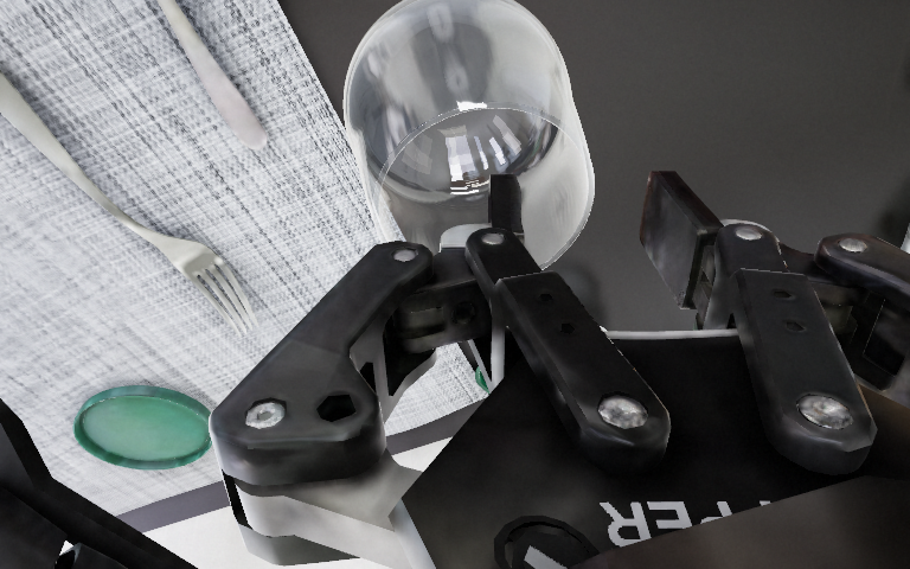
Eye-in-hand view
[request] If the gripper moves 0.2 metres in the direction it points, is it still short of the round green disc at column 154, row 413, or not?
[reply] no
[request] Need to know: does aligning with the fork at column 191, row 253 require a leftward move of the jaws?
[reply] yes
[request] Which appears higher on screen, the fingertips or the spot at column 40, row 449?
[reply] In the frame, the fingertips appear higher than the spot at column 40, row 449.
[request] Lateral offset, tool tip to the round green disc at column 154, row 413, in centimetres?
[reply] Roughly 23.5 centimetres to the left for the round green disc at column 154, row 413.
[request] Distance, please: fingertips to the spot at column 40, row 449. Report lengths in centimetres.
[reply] My estimate: 42.1 centimetres.
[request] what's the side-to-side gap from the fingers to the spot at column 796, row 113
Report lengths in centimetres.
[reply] It's 14.1 centimetres to the right.
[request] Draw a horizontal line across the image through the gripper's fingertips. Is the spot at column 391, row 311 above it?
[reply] No.
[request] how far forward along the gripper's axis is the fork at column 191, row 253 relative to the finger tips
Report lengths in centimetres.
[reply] About 11.6 centimetres.
